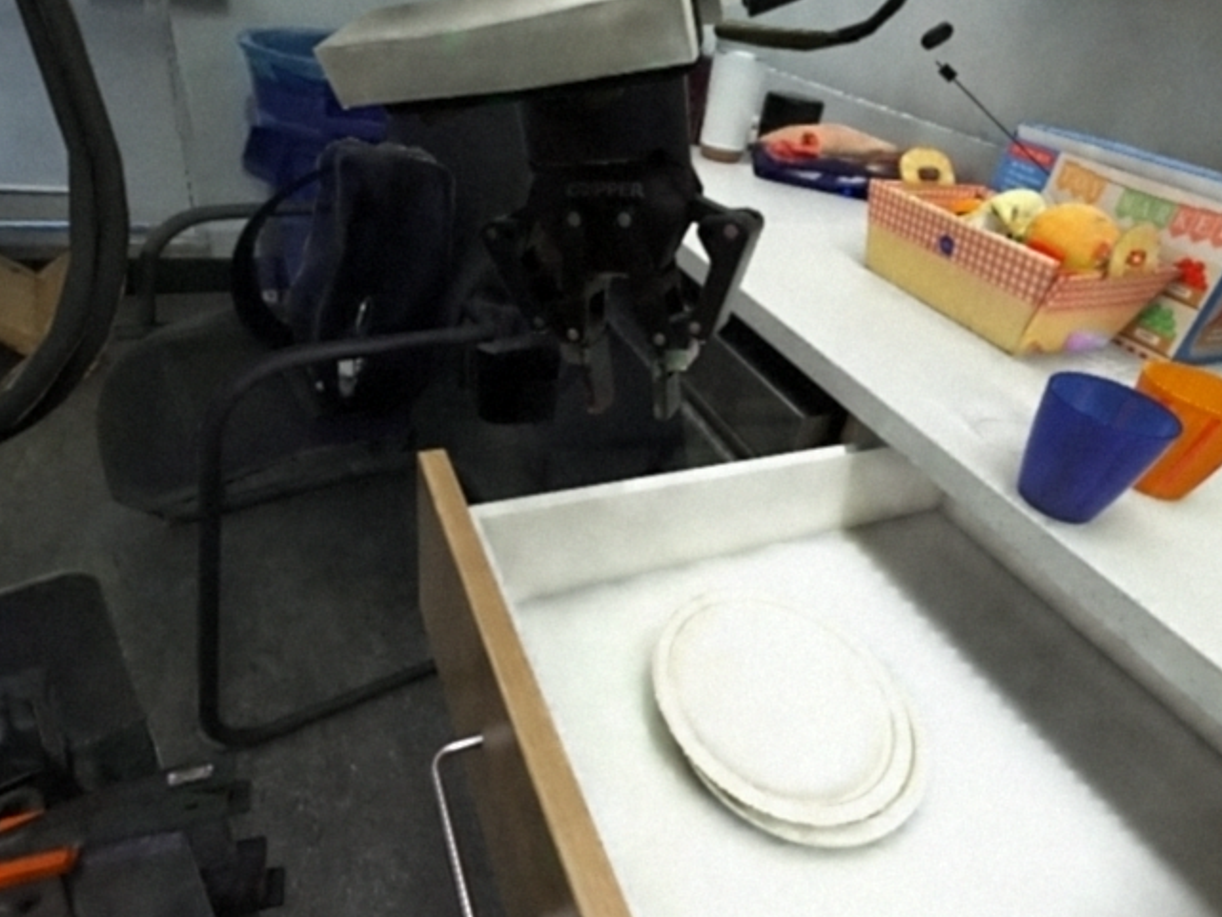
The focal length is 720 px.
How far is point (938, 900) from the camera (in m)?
0.416
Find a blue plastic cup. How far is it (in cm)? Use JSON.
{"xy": [1097, 439], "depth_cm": 42.6}
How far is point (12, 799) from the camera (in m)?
0.347
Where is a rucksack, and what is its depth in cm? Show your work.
Pixel: (346, 286)
Edge pixels: (234, 244), (451, 244)
Apparent span = 451 - 234 = 217 px
Actual span ≈ 30.8 cm
Depth = focal length * actual span / apparent span = 720 * 30.8 / 217 = 102.2 cm
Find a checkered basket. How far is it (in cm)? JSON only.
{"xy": [910, 222], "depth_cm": 76.5}
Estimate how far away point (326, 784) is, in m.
1.121
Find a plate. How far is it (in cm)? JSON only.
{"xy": [727, 649], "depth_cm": 51.7}
